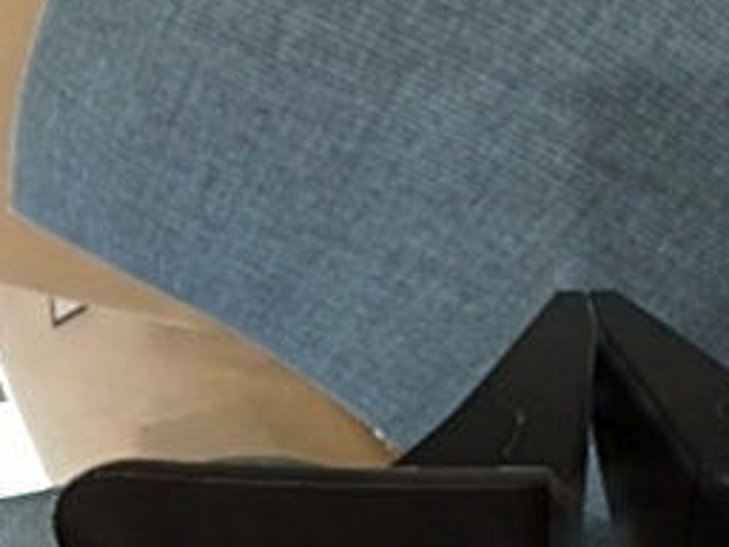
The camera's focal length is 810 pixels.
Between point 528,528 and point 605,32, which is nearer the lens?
point 528,528
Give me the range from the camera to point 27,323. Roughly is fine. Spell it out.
twenty-three inches
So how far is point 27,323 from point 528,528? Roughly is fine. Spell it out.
twenty-four inches
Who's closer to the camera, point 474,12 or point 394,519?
point 394,519
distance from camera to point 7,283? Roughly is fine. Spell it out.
seventeen inches
